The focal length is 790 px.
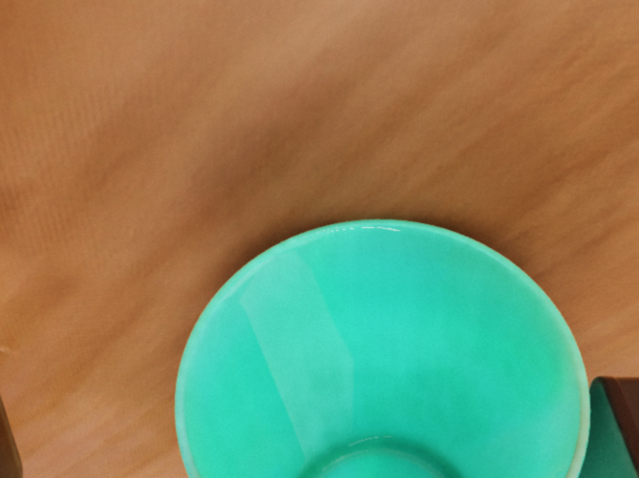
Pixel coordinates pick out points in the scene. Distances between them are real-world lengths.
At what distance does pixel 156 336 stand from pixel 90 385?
0.073ft

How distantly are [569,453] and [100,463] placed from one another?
113mm

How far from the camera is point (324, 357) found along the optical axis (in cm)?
12.9

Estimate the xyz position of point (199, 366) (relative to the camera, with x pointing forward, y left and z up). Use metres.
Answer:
(0.099, 0.015, -0.016)

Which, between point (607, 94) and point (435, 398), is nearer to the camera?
point (607, 94)

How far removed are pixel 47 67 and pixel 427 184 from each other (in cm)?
4.8

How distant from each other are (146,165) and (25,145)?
0.015m

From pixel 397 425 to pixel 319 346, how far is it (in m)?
0.033

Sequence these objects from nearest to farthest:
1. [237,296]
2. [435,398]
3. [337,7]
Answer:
[337,7] → [237,296] → [435,398]

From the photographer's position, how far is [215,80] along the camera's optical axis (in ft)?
0.299

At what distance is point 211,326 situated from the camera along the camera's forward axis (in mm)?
101

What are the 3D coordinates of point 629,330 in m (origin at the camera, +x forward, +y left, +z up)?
(0.129, -0.050, -0.015)

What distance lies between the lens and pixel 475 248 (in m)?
0.104

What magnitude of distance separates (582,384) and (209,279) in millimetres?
56

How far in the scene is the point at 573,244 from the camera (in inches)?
4.42

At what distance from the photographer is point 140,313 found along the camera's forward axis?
127 millimetres

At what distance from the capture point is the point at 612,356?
13.5 centimetres

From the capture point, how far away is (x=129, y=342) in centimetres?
13.3

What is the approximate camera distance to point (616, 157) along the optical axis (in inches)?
3.92

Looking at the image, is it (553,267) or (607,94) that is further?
(553,267)

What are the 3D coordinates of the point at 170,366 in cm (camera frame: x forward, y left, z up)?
(13.9, 2.6, -2.2)

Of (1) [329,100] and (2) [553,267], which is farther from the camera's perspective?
(2) [553,267]

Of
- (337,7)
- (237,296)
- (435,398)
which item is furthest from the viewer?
(435,398)
